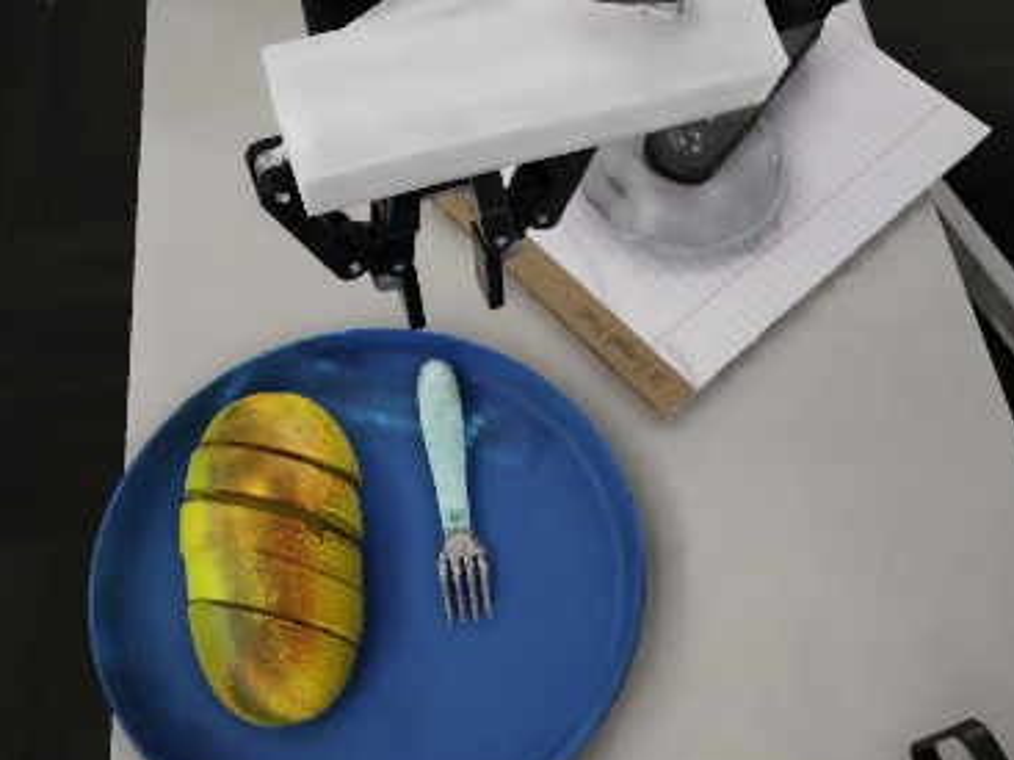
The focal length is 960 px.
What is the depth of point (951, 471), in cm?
50.7
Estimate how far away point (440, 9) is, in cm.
24.4
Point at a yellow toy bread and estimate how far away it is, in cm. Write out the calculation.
Location: (269, 573)
Endpoints: (270, 392), (270, 726)
Span in pixels = 726 - 392 = 334 px
Real span ~ 15.4 cm
Distance = focal length * real span / span in pixels = 960 * 15.4 / 334 = 44.3 cm
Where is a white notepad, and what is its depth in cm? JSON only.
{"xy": [841, 192], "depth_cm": 57.1}
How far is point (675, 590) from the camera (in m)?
0.466
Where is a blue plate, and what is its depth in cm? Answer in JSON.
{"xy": [435, 706], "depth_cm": 42.9}
